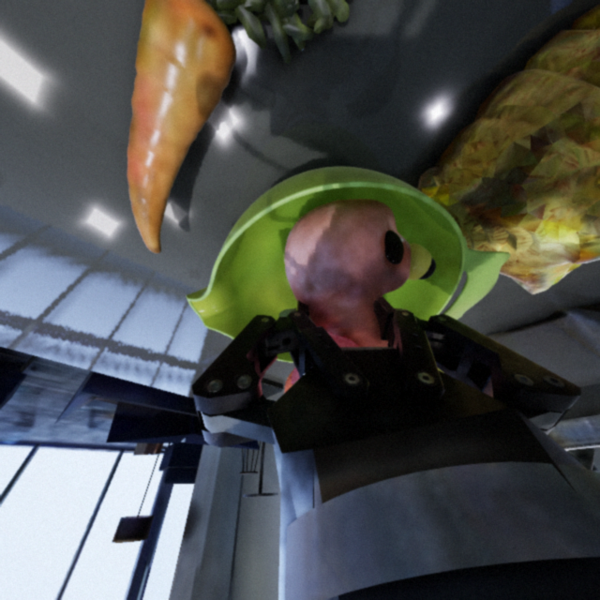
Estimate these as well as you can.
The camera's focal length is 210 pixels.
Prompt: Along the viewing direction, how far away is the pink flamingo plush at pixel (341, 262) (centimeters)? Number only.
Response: 11.6

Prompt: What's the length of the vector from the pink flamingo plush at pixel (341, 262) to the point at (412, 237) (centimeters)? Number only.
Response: 10.6

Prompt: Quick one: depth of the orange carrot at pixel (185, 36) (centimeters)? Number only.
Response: 9.6

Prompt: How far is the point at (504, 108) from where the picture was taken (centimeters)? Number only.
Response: 13.0

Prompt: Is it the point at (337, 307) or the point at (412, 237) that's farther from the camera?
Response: point at (412, 237)

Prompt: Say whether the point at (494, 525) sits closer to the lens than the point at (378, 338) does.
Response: yes

